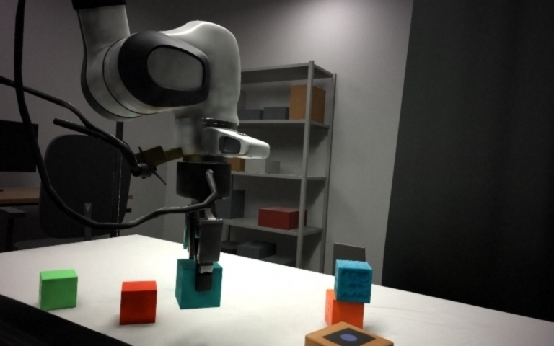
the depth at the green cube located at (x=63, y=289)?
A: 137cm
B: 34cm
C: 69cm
C
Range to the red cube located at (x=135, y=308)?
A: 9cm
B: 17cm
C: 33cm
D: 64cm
D
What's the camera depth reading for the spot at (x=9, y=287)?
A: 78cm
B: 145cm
A
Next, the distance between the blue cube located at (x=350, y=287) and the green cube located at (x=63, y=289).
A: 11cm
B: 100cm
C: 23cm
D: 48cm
D
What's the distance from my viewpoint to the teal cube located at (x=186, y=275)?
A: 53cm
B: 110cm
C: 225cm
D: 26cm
A
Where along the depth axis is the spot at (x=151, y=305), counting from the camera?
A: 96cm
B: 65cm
B
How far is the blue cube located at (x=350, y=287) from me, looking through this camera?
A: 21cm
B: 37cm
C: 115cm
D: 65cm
D
